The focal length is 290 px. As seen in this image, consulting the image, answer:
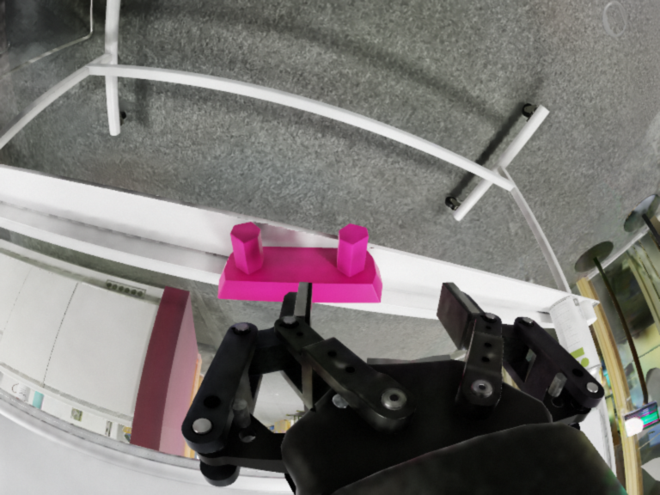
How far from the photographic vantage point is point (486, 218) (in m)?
1.197

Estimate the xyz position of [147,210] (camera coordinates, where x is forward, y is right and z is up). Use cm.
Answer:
(24.2, -17.4, 3.6)

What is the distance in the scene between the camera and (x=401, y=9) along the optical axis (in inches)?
22.60

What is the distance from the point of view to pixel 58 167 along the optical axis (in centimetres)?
88.9

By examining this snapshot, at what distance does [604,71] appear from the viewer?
0.577 meters

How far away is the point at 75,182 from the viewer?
0.200 m

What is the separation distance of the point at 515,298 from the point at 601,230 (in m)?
1.604

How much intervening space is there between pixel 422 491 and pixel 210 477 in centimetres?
6.5

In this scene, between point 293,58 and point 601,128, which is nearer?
point 293,58

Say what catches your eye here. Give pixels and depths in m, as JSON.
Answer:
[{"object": "magenta holder", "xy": [337, 265], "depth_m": 0.264}, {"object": "whiteboard stand", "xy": [421, 279], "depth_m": 0.340}]

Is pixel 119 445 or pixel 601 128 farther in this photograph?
pixel 601 128

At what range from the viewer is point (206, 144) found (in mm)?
908

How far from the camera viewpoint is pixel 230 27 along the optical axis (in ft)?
1.993

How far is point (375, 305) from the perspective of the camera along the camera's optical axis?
34.3 cm

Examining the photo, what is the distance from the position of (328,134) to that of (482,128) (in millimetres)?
527

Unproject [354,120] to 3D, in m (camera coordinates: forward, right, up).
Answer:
(0.643, 0.057, 0.297)

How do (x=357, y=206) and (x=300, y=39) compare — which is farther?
(x=357, y=206)

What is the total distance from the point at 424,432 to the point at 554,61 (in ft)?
3.596
